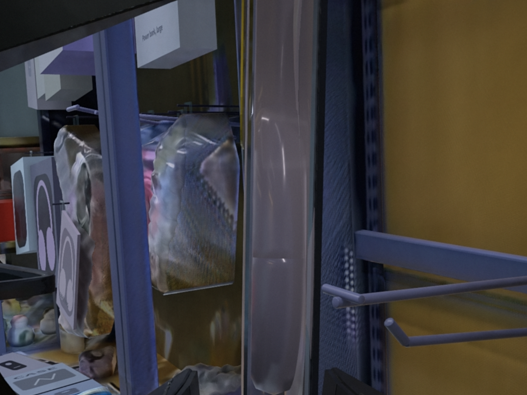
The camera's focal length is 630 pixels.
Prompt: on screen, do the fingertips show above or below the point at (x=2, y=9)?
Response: Below

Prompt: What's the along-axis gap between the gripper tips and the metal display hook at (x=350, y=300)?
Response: Approx. 0.141 metres

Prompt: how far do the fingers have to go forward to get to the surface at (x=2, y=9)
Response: Approx. 0.041 metres

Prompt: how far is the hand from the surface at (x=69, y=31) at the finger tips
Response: Approx. 0.084 metres

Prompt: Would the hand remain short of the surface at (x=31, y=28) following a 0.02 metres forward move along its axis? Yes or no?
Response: Yes

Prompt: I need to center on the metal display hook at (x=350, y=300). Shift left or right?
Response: Right

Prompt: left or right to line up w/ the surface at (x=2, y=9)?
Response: Left

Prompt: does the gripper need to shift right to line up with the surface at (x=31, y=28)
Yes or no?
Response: No

